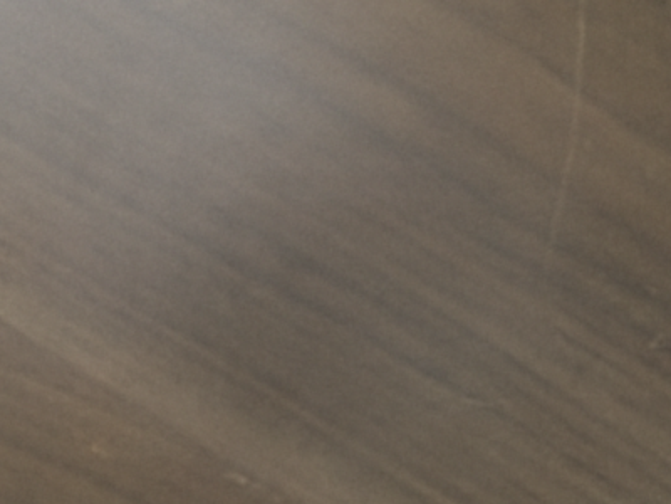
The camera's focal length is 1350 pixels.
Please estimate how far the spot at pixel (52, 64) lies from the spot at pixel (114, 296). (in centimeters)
Best guess: 4.6 centimeters.
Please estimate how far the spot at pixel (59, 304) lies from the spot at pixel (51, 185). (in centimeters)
Best guess: 2.4 centimeters.
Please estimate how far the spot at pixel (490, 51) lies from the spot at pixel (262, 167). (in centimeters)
Best guess: 4.7 centimeters.
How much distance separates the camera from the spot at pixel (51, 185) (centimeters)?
Looks like 25.3 centimeters.
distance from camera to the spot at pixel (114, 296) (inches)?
Roughly 10.2 inches from the viewpoint.
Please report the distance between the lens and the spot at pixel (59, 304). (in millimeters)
259 millimeters, roughly.
